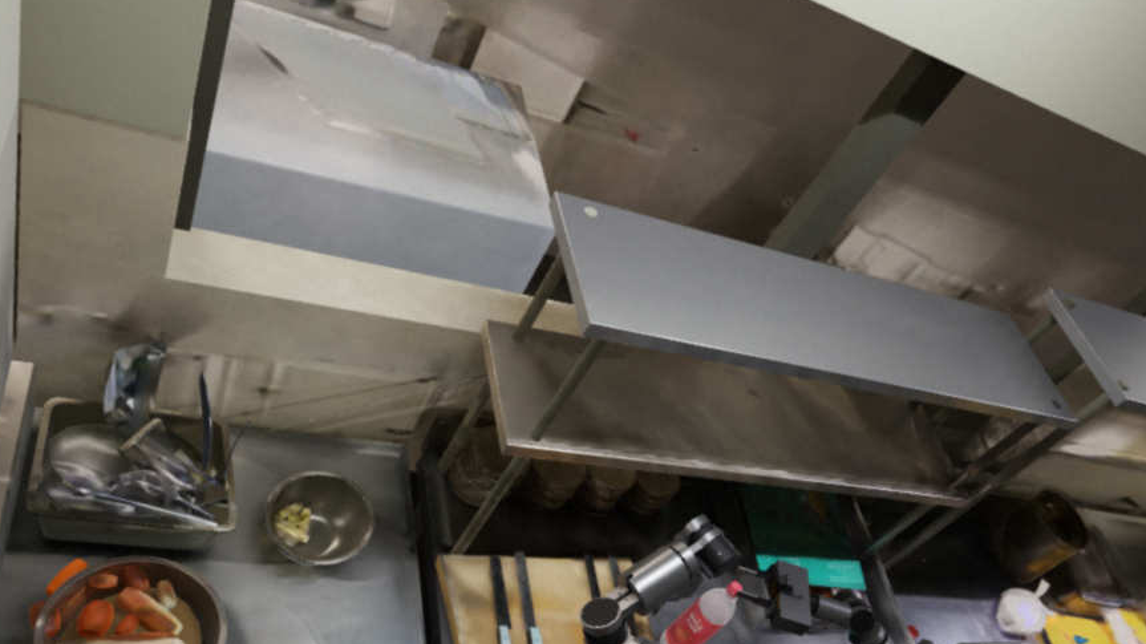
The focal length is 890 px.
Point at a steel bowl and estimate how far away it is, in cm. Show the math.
Location: (300, 521)
Edges: (264, 518), (374, 518)
Size in the image = 374 − 264 = 110 px
Real size ≈ 20.9 cm
Depth = focal length × real size / size in the image = 890 × 20.9 / 110 = 169.1 cm
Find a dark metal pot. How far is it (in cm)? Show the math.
Location: (1028, 539)
Edges: (998, 566), (1074, 509)
Size in the image = √((1074 − 998)² + (566 − 509)²) = 95 px
Real size ≈ 31.3 cm
Depth = focal length × real size / size in the image = 890 × 31.3 / 95 = 293.2 cm
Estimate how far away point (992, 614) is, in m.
2.80
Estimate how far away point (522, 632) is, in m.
1.85
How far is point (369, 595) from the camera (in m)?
1.80
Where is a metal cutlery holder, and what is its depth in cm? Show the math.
Location: (104, 449)
Edges: (126, 545), (153, 342)
Size in the image = √((153 − 126)² + (545 − 342)²) = 205 px
Real size ≈ 36.8 cm
Depth = focal length × real size / size in the image = 890 × 36.8 / 205 = 159.8 cm
